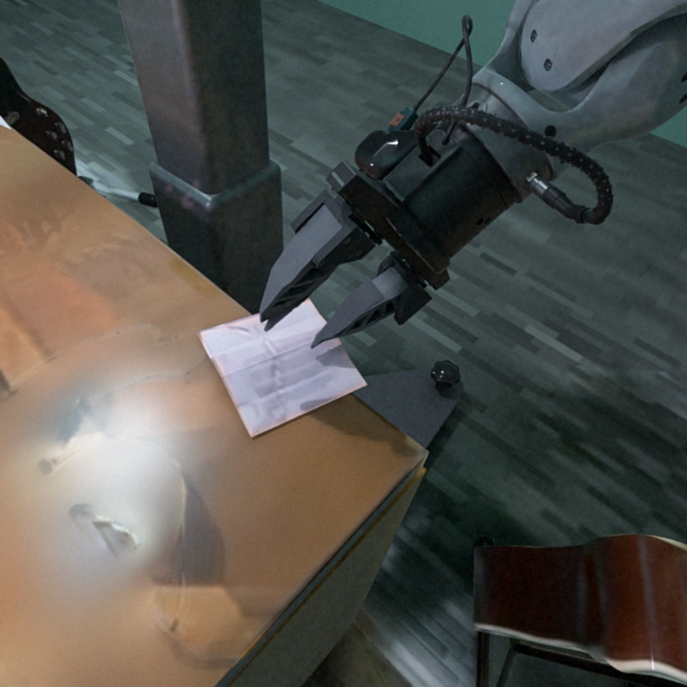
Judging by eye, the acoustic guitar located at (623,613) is 39.6 cm from the camera.
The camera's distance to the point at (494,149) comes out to 28.1 cm.
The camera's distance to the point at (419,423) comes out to 105.6 cm.
